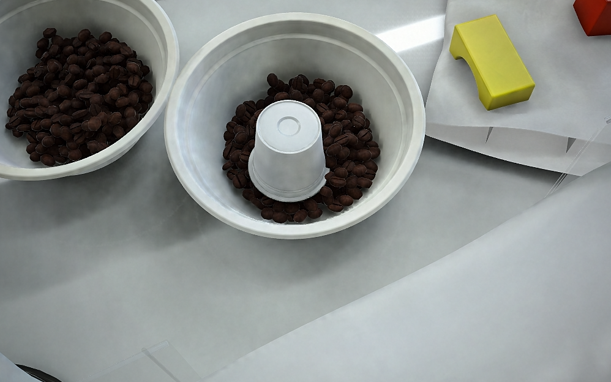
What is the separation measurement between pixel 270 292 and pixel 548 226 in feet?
0.658

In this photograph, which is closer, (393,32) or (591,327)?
(591,327)

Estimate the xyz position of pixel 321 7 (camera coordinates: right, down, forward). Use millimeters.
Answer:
(12, -138, 496)

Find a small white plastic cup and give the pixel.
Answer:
(278, 168)

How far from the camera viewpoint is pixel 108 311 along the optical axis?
1.304 ft

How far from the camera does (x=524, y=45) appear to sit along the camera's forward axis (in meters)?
0.453

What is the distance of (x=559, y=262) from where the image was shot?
23.2cm

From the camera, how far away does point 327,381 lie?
217mm

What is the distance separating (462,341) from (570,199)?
0.234ft

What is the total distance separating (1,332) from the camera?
1.289ft

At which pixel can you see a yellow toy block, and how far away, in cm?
(501,55), 42.1 cm

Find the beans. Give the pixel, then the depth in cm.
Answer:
(62, 47), 45.9 cm

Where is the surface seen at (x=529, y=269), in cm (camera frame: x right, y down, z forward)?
(7.9, 2.7, 23.2)

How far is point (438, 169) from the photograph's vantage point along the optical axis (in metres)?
0.435

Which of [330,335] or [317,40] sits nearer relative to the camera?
[330,335]

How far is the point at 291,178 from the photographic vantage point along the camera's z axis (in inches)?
15.22

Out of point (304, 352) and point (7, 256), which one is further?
point (7, 256)

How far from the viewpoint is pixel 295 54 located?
439mm

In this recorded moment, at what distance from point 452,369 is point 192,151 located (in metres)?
0.230

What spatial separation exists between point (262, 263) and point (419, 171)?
12.0 centimetres
